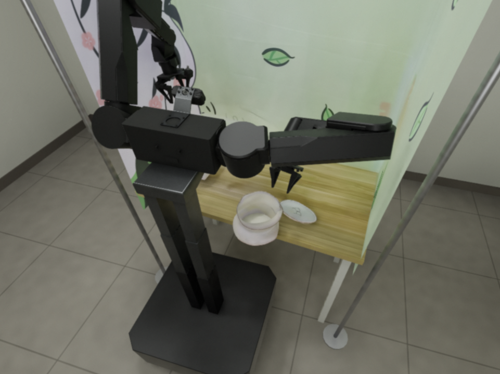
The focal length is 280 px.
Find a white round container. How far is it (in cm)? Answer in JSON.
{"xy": [252, 230], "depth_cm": 101.6}
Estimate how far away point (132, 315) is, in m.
1.632
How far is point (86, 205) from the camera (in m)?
2.199
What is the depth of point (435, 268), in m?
1.885
